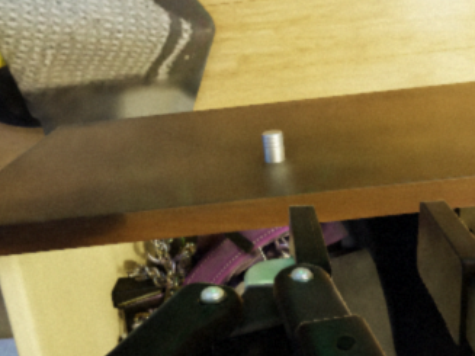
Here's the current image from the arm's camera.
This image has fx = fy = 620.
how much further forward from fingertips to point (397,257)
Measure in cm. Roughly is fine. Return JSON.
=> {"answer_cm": 23}
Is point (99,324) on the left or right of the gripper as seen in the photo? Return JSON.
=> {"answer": "left"}
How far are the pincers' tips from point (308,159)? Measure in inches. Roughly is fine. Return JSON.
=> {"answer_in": 7}
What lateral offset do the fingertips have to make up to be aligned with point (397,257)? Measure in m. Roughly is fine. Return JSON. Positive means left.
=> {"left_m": -0.07}
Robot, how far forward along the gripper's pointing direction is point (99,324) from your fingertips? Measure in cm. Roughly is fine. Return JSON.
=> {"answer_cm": 23}
